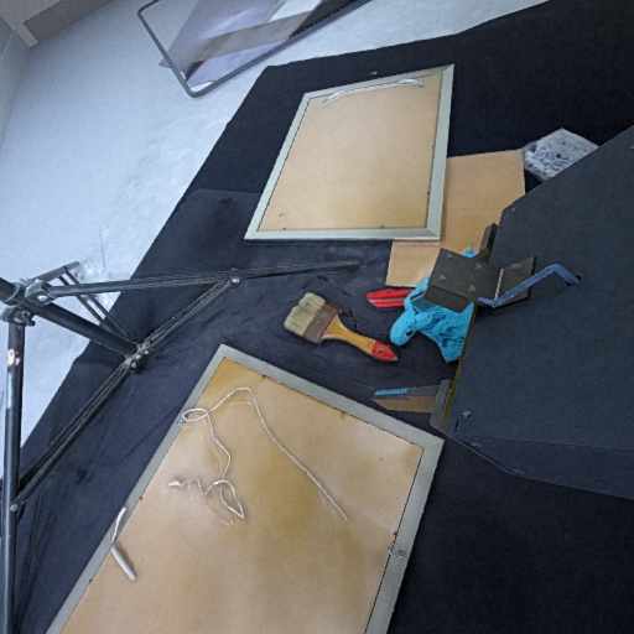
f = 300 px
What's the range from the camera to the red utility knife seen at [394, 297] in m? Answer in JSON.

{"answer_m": 0.510}

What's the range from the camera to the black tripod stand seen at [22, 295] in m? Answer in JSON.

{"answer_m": 0.401}

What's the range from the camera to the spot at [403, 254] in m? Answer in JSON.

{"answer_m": 0.559}

